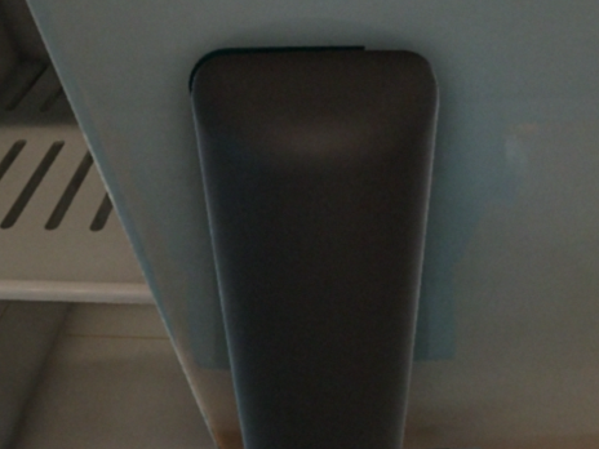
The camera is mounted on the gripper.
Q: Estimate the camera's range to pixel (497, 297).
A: 68 millimetres.
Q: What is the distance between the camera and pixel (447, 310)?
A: 70 millimetres.
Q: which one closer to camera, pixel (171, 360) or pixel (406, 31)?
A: Pixel (406, 31).
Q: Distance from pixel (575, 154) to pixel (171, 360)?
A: 346 millimetres.
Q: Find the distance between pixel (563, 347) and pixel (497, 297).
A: 19 millimetres.
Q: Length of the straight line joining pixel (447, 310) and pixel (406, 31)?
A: 41 millimetres.
